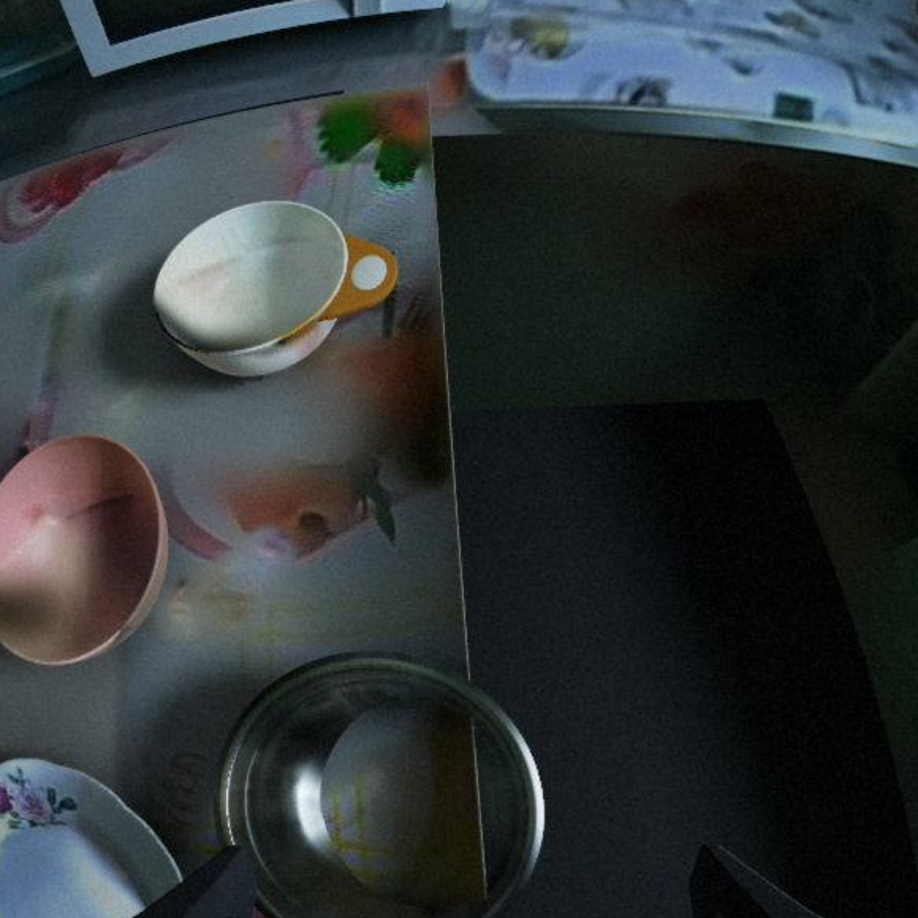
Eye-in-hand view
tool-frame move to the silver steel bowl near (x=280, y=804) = 7.8 centimetres to the left, 8.8 centimetres down, 10.3 centimetres forward.
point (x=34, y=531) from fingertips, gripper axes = 22.2 centimetres to the left, 0.5 centimetres up, 16.7 centimetres forward.
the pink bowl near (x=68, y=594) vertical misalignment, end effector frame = 2.6 centimetres down.
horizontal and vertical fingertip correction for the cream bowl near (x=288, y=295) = 10.6 centimetres to the left, 11.6 centimetres up.
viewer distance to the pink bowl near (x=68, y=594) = 26.5 centimetres.
